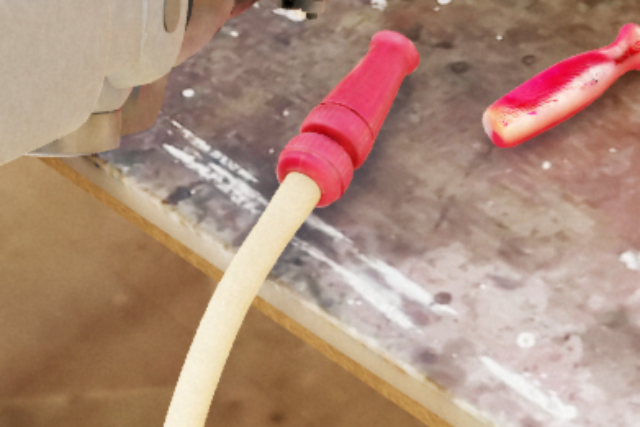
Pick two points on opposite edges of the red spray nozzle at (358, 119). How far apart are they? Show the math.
True span ≈ 2.9 cm
Edges: (324, 98), (378, 132)
Span in pixels = √((378 - 324)² + (132 - 98)²) = 64 px
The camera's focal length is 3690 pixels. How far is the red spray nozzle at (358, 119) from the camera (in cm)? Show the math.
Depth = focal length · true span / span in pixels = 3690 · 2.9 / 64 = 167.2 cm
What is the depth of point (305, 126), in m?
1.690
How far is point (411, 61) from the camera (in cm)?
172.8
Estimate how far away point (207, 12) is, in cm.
146.6
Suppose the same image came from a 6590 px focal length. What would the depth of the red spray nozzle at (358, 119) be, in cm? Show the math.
Depth = focal length · true span / span in pixels = 6590 · 2.9 / 64 = 298.6 cm
